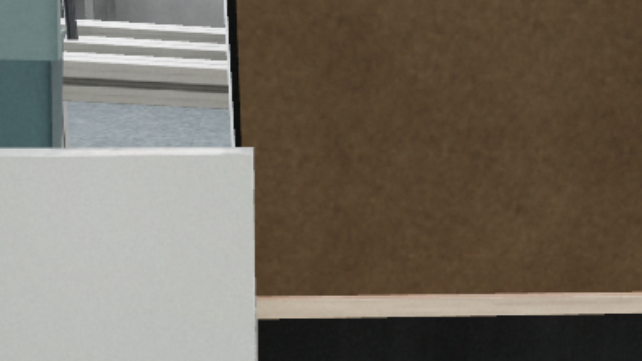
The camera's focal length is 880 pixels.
pixel (601, 167) distance from viewpoint ... 0.469 m
depth at pixel (615, 138) ... 0.464 m
distance from camera to pixel (345, 139) ... 0.458 m
pixel (134, 57) observed depth ... 0.884 m
